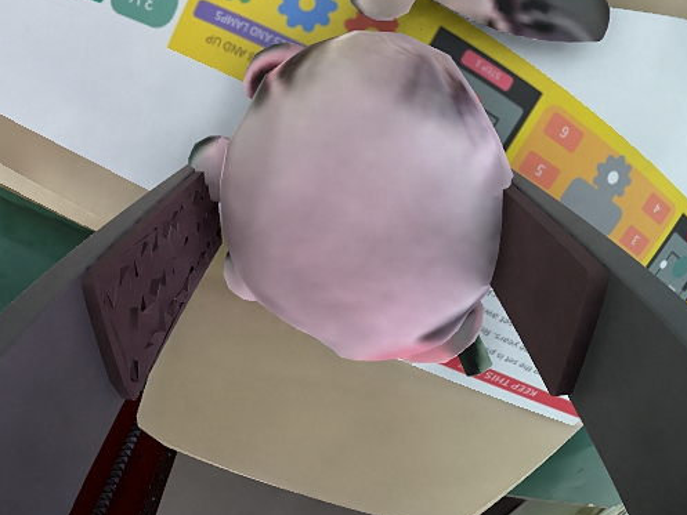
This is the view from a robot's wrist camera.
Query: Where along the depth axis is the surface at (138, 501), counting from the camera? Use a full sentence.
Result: The surface at (138, 501) appears at a camera distance of 0.495 m.
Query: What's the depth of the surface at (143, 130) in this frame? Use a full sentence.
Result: Along the camera's viewing axis, the surface at (143, 130) is 0.112 m out.
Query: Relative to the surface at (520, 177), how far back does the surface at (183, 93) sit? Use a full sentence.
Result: The distance from the camera to the surface at (183, 93) exceeds that to the surface at (520, 177) by 0.028 m.
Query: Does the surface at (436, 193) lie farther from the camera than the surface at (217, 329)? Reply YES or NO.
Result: NO.
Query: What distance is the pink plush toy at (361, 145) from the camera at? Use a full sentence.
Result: The pink plush toy at (361, 145) sits 0.068 m from the camera.
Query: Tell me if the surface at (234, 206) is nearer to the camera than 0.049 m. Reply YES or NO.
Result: NO.
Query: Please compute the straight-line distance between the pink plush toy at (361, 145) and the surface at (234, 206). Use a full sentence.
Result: The surface at (234, 206) lies at a distance from the pink plush toy at (361, 145) of about 0.026 m.
